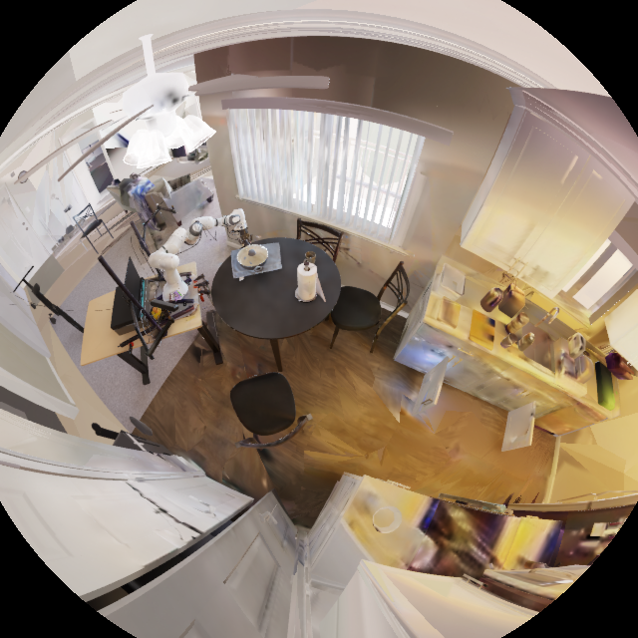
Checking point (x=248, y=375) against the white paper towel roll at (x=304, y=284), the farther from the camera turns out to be point (x=248, y=375).
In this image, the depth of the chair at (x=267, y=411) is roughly 172 cm.
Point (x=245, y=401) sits 174 cm from the camera.
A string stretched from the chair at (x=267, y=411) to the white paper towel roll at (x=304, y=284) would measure 94 cm.
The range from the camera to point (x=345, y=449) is 200 cm.
